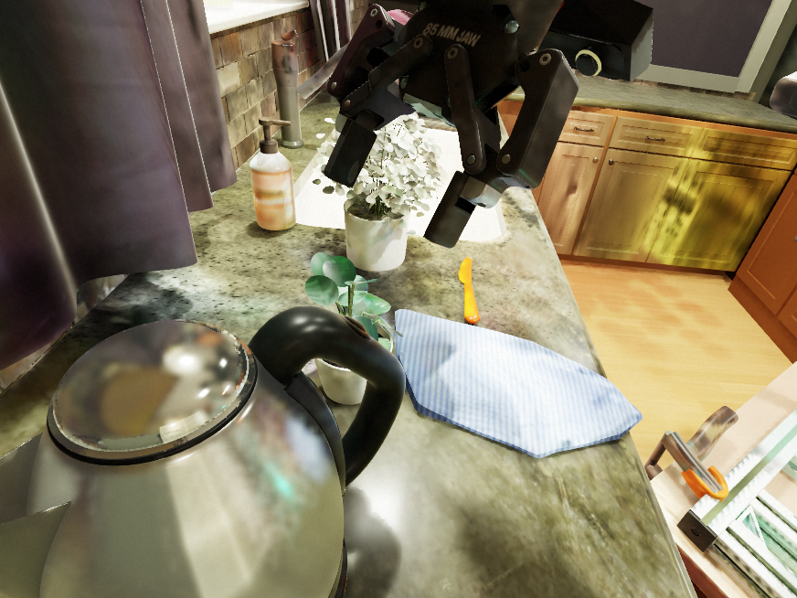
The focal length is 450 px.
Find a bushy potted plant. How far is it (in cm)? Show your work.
Location: (369, 228)
Edge pixels: (358, 268), (424, 124)
Apparent size = sqrt((424 - 358)^2 + (268 - 124)^2) = 158 px
Actual size ≈ 23.2 cm
Distance from the camera = focal length * actual size / apparent size = 450 * 23.2 / 158 = 66.1 cm
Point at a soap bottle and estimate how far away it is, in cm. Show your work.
Location: (269, 209)
Edge pixels: (269, 154), (276, 230)
Apparent size = sqrt((276 - 269)^2 + (230 - 154)^2) = 76 px
Actual size ≈ 12.3 cm
Distance from the camera = focal length * actual size / apparent size = 450 * 12.3 / 76 = 72.8 cm
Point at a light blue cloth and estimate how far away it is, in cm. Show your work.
Location: (505, 370)
Edge pixels: (395, 346), (624, 434)
Apparent size = sqrt((624 - 395)^2 + (434 - 346)^2) = 245 px
Actual size ≈ 27.3 cm
Distance from the camera = focal length * actual size / apparent size = 450 * 27.3 / 245 = 50.1 cm
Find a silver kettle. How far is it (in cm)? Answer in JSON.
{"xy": [232, 525], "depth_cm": 20.1}
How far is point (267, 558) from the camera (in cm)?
21.7
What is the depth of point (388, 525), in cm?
38.2
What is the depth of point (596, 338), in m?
2.084
